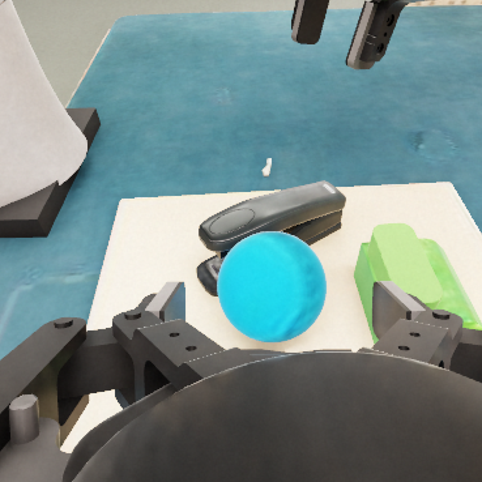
For a student exercise: find the displacement, in the gripper frame, from the fingertips to the spot at [0, 116]. (Unit: centimetres)
left by 20.4 cm, up by 9.3 cm, forward by 14.7 cm
Report the depth value at the blue ball. (Unit: centimetres)
22.1 cm
Is the blue ball left or right of the gripper, and by how much (centimetres)?
left by 0.4 cm
